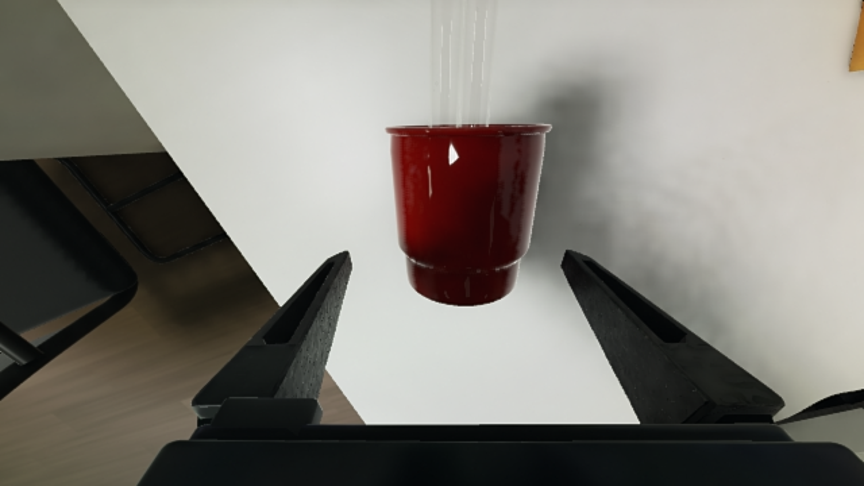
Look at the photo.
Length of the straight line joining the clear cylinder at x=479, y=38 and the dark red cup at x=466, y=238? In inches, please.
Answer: 4.2 in
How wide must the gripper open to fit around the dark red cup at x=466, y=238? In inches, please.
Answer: 2.7 in
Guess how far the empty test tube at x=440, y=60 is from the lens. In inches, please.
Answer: 5.6 in
